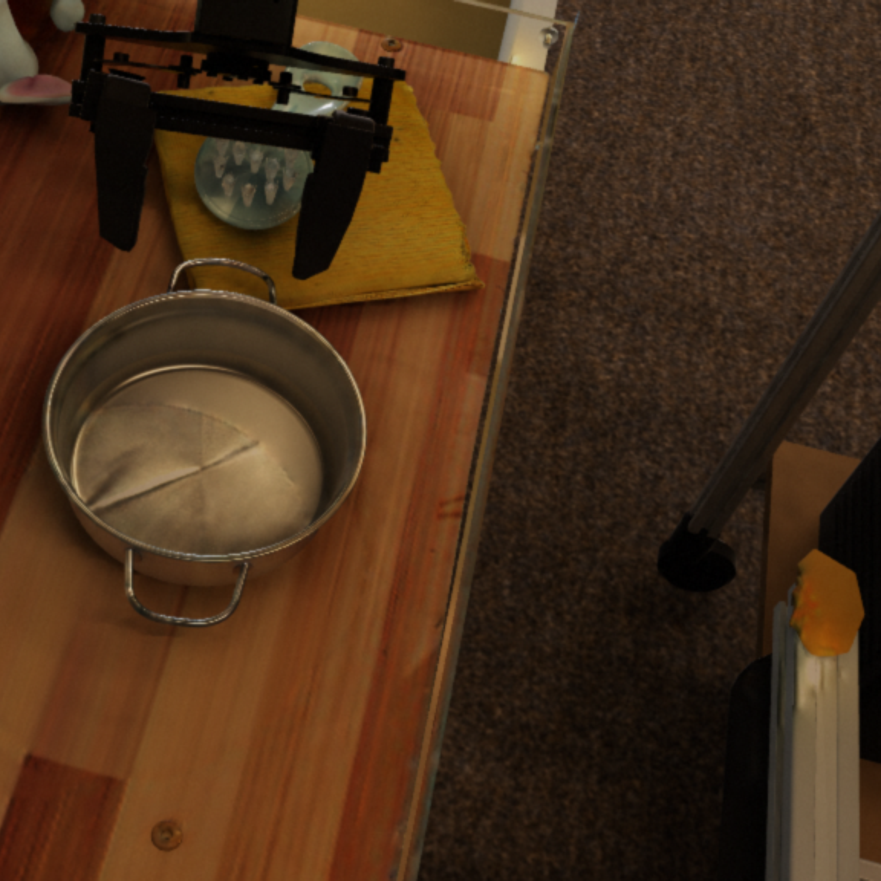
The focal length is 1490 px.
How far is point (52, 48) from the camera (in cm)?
57.0
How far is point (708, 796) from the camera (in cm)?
98.0
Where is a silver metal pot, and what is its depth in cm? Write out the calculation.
Pixel: (221, 403)
Endpoints: (93, 324), (301, 551)
Apparent size = √((301 − 93)² + (551 − 324)²) = 308 px
True size ≈ 9.6 cm
Depth = focal length × true size / apparent size = 1490 × 9.6 / 308 = 46.4 cm
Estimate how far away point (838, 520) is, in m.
0.862
